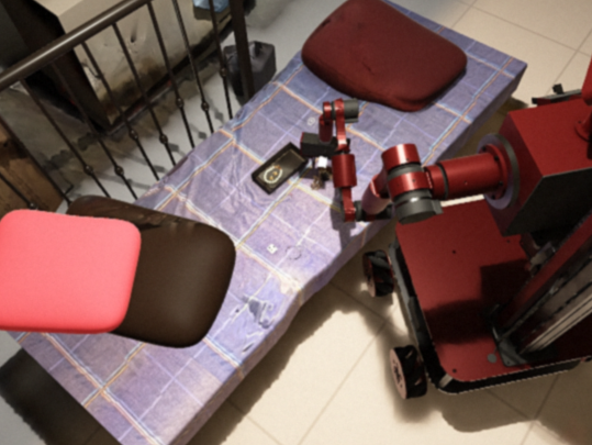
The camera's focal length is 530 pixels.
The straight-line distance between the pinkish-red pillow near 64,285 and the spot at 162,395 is 1.4 feet.
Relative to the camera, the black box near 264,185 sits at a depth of 6.3 feet.
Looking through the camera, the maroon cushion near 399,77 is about 6.4 feet away.
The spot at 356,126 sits 6.6 feet from the camera.
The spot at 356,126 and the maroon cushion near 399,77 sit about 0.8 feet from each other.
